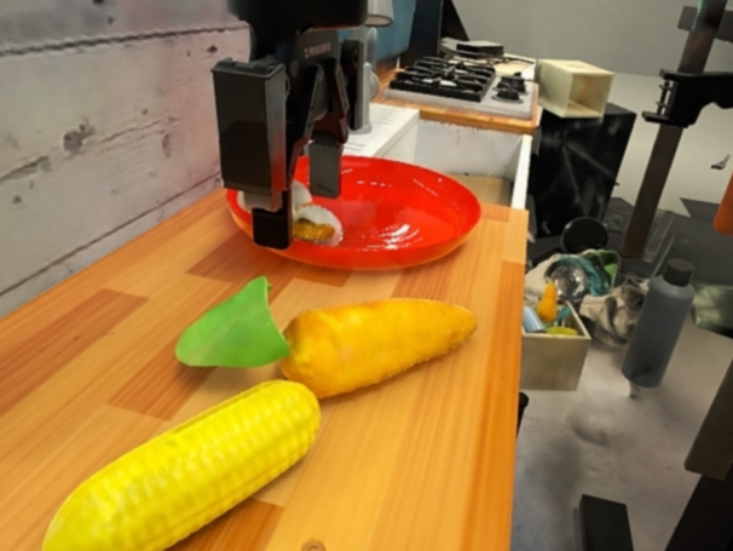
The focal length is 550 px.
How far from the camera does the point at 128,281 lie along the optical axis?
318mm

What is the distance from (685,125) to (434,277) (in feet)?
0.868

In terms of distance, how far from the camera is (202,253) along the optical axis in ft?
1.155

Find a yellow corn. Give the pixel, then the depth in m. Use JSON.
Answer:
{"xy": [140, 495], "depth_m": 0.165}

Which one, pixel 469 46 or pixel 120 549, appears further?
pixel 469 46

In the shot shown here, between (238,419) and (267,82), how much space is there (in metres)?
0.143

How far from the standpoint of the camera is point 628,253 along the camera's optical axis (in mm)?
503

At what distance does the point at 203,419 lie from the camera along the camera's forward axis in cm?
18.8

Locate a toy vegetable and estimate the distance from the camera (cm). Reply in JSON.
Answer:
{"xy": [335, 351], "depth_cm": 22.4}

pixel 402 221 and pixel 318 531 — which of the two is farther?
pixel 402 221

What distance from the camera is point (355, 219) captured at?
401 millimetres

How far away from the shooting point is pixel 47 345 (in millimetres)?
265

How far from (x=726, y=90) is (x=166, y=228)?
0.435 metres

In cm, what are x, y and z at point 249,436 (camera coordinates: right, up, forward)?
(-3.8, -5.2, 18.5)

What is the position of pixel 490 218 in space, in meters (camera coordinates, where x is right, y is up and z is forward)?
(0.100, 0.046, 0.436)

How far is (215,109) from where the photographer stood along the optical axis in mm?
257

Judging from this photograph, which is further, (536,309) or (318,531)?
(536,309)

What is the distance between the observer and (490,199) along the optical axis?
0.718 m

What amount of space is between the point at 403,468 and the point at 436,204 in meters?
0.270
